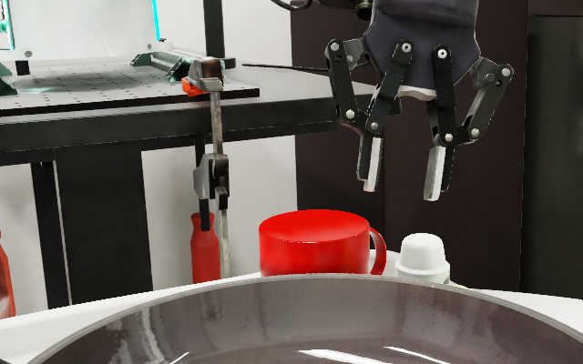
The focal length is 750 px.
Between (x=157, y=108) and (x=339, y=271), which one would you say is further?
(x=157, y=108)

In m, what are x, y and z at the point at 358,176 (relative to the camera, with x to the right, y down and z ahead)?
(0.048, -0.004, 0.529)

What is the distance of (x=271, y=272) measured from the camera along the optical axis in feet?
1.73

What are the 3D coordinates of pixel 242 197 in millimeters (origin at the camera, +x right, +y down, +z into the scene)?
(-131, 40, 1999)

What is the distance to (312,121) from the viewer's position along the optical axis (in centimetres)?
70.6

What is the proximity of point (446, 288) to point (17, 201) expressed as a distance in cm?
150.0

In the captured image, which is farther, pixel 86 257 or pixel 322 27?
pixel 322 27

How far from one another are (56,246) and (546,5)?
1.14 m

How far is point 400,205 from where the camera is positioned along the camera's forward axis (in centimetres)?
145.0

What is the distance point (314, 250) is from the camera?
1.664ft

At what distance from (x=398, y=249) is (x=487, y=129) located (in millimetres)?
303

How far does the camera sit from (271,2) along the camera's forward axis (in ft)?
6.29

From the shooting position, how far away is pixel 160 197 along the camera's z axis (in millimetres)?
1909

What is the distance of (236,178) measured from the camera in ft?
6.50

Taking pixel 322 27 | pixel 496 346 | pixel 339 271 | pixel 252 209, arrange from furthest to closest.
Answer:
1. pixel 252 209
2. pixel 322 27
3. pixel 339 271
4. pixel 496 346

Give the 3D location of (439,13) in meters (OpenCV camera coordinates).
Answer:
(0.101, -0.115, 0.508)

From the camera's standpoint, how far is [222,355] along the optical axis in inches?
18.96

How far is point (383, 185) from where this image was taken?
1433mm

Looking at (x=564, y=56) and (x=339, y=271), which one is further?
(x=564, y=56)

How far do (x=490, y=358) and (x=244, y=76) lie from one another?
56.3 cm

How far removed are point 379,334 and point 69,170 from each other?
14.01 inches

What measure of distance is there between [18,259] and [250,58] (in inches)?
29.90

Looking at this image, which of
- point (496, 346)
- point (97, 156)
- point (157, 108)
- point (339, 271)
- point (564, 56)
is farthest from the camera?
point (564, 56)
